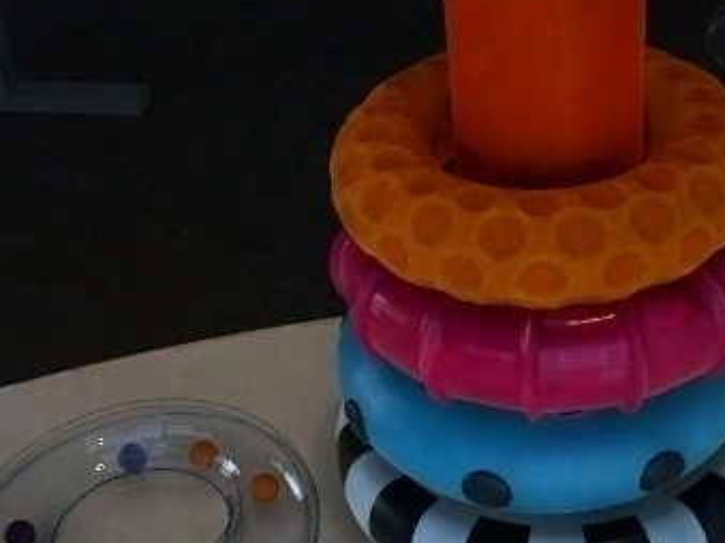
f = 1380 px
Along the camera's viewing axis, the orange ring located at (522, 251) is 9.8 inches out.
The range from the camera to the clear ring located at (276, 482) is 12.5 inches.
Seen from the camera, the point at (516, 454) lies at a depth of 11.0 inches.
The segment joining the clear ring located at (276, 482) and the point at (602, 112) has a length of 4.6 inches.
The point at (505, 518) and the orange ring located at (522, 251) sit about 2.9 inches from each other.
